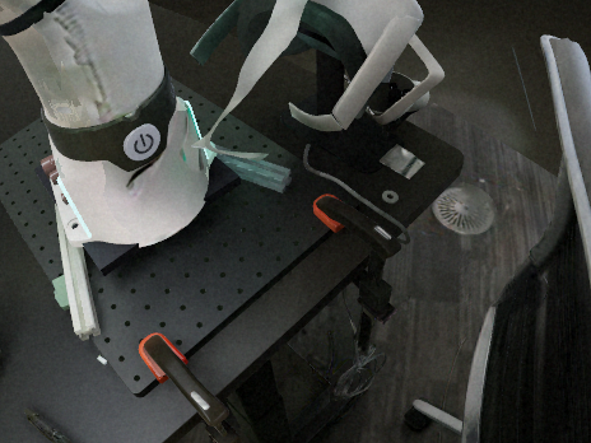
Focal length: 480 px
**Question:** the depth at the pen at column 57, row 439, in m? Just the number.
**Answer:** 0.356

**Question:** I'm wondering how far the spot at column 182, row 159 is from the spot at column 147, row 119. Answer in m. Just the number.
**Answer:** 0.073

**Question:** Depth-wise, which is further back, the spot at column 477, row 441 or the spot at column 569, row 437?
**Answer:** spot at column 477, row 441

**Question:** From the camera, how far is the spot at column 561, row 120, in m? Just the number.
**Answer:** 0.326

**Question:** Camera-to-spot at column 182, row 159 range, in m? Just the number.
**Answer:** 0.436

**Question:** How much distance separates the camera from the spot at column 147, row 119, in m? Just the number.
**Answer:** 0.369

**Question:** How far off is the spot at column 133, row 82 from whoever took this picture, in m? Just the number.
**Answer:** 0.341

